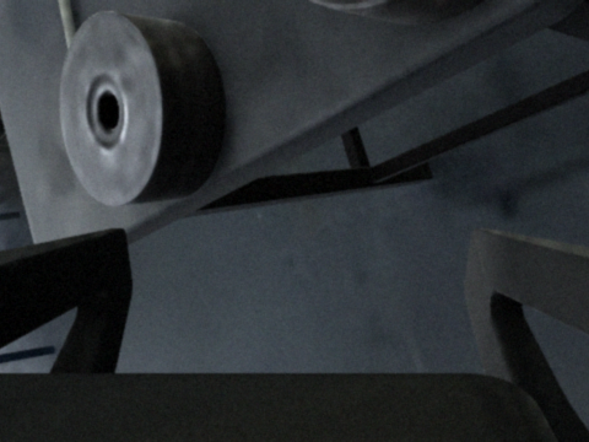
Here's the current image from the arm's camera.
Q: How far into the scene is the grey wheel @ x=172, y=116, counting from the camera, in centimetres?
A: 27.6
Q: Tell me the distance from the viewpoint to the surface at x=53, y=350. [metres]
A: 1.718
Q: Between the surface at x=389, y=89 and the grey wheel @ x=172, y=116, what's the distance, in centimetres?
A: 10.1
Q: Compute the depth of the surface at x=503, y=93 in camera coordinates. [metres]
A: 0.765
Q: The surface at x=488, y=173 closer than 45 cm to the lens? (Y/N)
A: N
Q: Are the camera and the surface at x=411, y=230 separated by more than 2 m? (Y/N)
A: N
